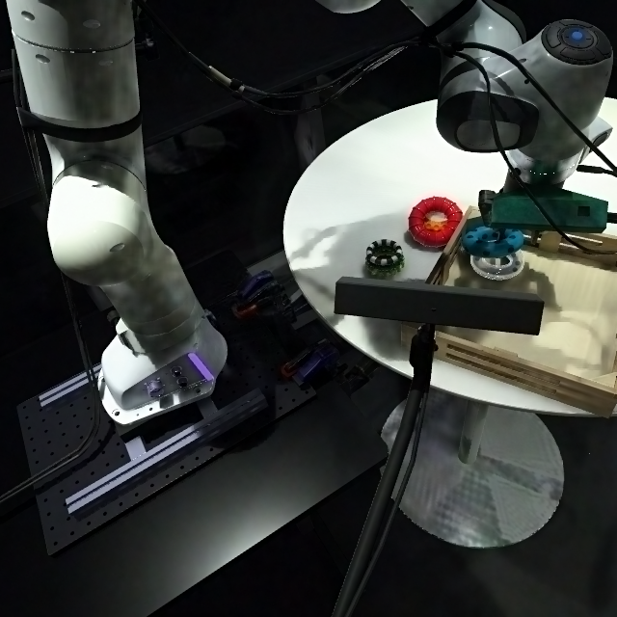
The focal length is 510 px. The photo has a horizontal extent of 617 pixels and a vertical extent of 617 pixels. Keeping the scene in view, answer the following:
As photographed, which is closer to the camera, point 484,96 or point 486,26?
point 484,96

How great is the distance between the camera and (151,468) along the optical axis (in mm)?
782

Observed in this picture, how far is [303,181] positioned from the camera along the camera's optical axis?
1.103 m

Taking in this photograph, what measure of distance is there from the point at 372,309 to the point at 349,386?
50.0cm

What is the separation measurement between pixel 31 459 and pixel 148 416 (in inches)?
8.87

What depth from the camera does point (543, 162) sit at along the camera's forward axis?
617 millimetres

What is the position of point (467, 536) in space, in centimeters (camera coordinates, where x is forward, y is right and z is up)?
(155.6, 48.3, -69.5)

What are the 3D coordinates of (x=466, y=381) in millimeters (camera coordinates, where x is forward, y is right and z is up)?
(713, 220, -102)

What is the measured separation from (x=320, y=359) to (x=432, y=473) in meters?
1.057

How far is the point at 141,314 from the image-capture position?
71.0cm

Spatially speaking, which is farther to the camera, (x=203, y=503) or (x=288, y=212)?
(x=288, y=212)

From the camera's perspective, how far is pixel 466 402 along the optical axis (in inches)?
73.47

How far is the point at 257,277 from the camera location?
0.994m

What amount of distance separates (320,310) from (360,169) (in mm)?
417

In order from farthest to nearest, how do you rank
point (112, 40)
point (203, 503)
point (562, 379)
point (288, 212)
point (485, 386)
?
point (288, 212)
point (203, 503)
point (485, 386)
point (562, 379)
point (112, 40)

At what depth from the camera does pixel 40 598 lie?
2.327ft

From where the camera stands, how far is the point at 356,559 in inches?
16.47
